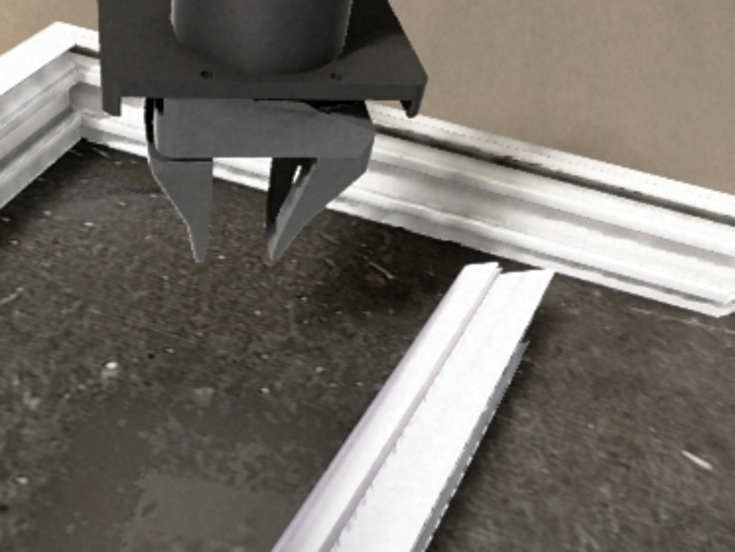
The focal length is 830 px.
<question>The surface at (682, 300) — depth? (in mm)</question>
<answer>around 524 millimetres</answer>
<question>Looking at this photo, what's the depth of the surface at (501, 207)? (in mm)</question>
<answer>around 531 millimetres</answer>
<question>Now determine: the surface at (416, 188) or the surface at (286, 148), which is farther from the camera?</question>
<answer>the surface at (416, 188)</answer>
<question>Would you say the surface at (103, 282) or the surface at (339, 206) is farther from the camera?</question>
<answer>the surface at (339, 206)</answer>
